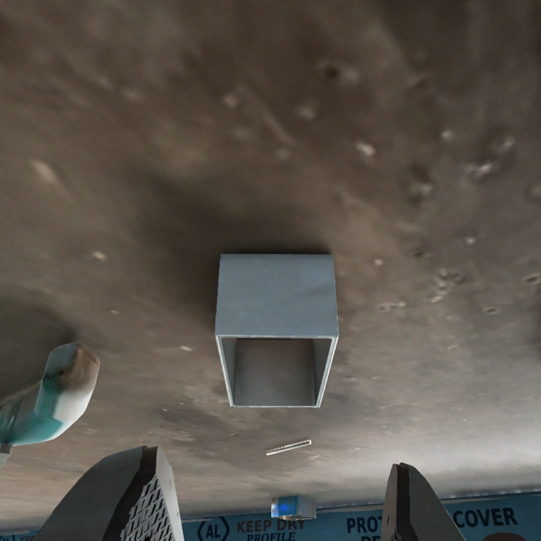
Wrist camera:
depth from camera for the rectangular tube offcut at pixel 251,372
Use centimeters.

About 14.3cm

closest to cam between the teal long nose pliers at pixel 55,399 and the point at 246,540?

The teal long nose pliers at pixel 55,399

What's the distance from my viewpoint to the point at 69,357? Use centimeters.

About 13.5cm

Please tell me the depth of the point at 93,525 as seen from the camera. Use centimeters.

About 6.9cm

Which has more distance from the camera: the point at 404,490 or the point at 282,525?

The point at 282,525

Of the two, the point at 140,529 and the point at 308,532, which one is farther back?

The point at 308,532

